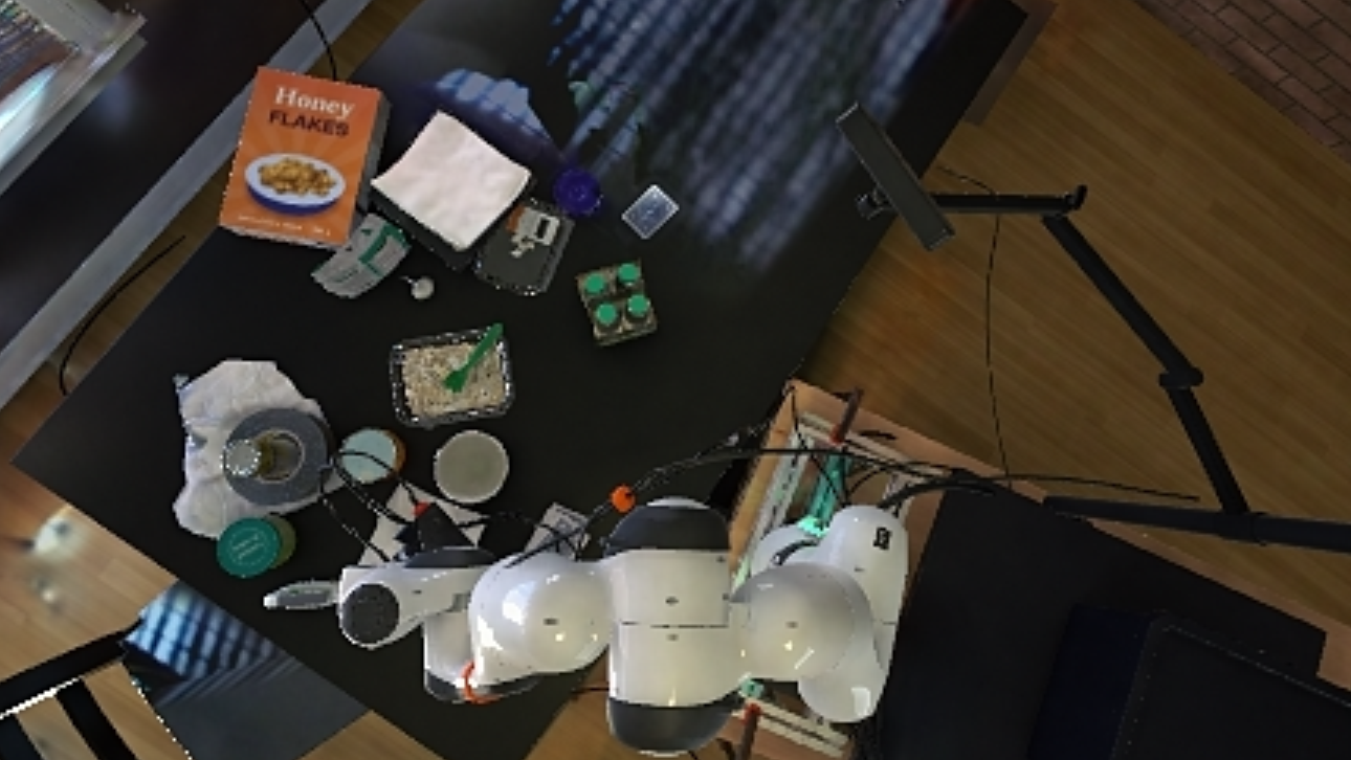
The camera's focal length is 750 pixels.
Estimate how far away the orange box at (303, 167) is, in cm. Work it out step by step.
Real span ≈ 29.0 cm
Edge pixels: (287, 241), (323, 78)
Span in the image = √((323 - 287)² + (241 - 78)²) = 167 px
Distance = focal length × real span / span in the image = 750 × 29.0 / 167 = 130.2 cm
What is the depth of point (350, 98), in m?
1.30
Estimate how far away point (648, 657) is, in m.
0.64
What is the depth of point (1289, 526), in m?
0.88
